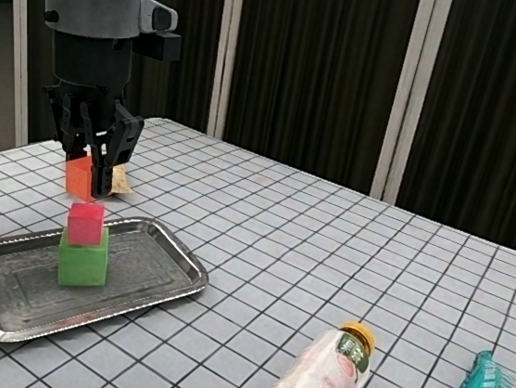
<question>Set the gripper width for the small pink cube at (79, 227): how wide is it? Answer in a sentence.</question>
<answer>It's about 3.8 cm across.</answer>
